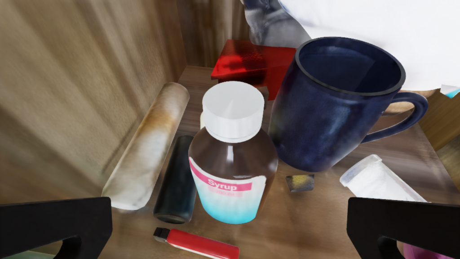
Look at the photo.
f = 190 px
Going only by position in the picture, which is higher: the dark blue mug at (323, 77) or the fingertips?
In the picture, the dark blue mug at (323, 77) appears higher than the fingertips.
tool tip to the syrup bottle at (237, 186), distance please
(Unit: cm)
5.1 centimetres, roughly.
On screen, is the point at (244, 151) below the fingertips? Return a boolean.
False.
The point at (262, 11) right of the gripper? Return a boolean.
true
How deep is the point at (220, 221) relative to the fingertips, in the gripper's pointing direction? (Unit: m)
0.110 metres forward.
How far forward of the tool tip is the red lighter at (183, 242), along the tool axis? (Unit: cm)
I'd say 8.5 centimetres.
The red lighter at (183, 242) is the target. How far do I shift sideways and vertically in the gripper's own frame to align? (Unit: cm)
Shift 3.9 centimetres left and 7.1 centimetres down.
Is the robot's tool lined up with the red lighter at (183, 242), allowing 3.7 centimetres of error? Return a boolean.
false
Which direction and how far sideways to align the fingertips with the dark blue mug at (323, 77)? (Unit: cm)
Around 10.5 centimetres right.
